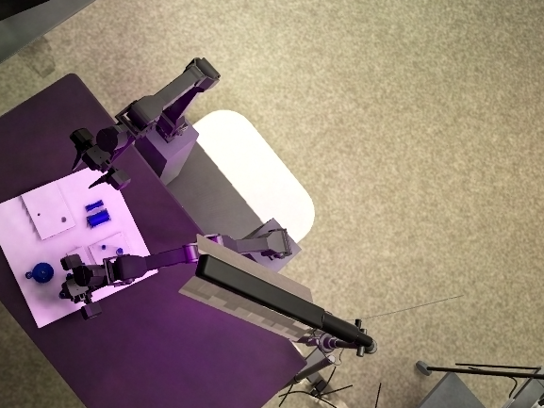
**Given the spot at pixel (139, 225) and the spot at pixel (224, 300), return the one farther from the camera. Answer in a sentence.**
The spot at pixel (139, 225) is the more distant one.

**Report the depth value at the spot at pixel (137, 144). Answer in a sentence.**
It's 2.30 m away.

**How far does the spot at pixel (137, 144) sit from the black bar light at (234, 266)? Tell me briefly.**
Roughly 0.97 m in a straight line.

